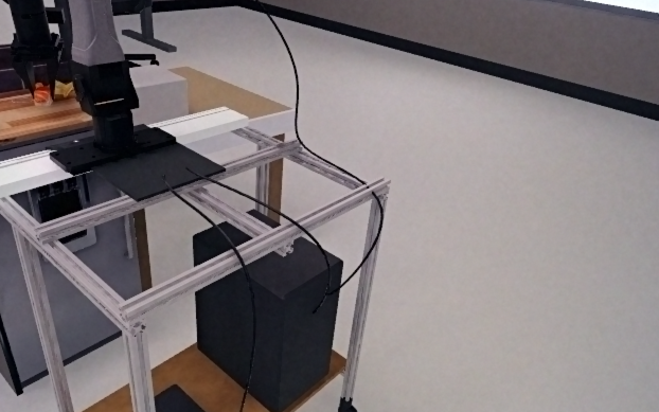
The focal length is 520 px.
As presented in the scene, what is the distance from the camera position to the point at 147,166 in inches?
33.22

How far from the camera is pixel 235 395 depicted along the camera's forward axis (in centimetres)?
103.1

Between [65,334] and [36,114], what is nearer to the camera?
[36,114]

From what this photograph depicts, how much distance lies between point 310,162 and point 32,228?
480 millimetres

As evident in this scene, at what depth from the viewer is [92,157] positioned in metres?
0.84

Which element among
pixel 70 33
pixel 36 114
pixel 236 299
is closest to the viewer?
pixel 236 299

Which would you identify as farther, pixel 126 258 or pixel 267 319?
pixel 126 258

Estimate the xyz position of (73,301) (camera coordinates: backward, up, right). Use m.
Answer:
(-1.189, -0.221, -0.594)

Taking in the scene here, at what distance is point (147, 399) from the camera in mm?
646

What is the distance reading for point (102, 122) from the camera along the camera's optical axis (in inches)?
32.51

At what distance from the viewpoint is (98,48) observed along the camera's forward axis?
30.97 inches

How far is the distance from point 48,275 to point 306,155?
0.63m

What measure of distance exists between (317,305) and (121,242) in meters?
0.56

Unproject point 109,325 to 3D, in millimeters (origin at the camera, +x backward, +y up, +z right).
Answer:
(-1301, -303, -558)

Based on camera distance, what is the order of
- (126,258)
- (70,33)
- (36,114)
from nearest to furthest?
(36,114) < (70,33) < (126,258)

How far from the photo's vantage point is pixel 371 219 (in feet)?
3.06

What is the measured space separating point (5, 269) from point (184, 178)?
1.657 feet

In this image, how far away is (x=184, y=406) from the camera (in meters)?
0.95

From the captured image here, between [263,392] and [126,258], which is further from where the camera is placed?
[126,258]

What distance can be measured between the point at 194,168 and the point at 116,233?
0.47 meters

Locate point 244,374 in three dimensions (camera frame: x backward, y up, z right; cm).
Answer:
(-101.8, -33.3, -16.9)

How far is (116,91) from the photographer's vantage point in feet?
2.72

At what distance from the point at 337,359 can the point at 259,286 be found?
0.36m
